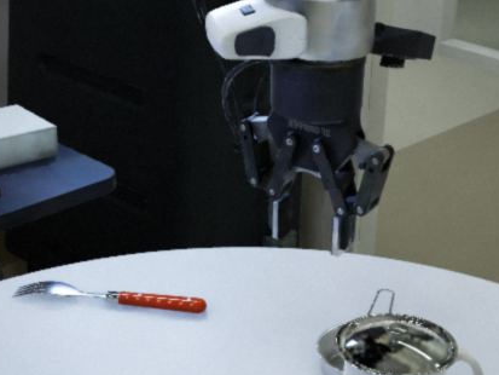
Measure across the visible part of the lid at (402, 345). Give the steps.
Real size ≈ 9.7 cm
Opposite edges: (335, 345), (457, 345)
Size in the image = 457 − 335 = 122 px
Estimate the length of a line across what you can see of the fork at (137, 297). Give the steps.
Real size ≈ 19.1 cm
Opposite edges: (19, 287), (206, 304)
Size in the image = √((206 − 19)² + (304 − 287)²) = 188 px
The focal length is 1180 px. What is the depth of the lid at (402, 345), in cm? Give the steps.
Distance = focal length × real size / size in the image = 1180 × 9.7 / 122 = 93.8 cm
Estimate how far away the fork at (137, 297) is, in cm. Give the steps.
Distance = focal length × real size / size in the image = 1180 × 19.1 / 188 = 119.9 cm
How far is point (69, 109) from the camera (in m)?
2.366
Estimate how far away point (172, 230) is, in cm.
226.0
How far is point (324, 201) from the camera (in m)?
2.561
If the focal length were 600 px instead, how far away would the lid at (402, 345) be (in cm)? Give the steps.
Distance = focal length × real size / size in the image = 600 × 9.7 / 122 = 47.7 cm
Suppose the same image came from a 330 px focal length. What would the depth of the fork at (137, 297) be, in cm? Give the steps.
Distance = focal length × real size / size in the image = 330 × 19.1 / 188 = 33.5 cm
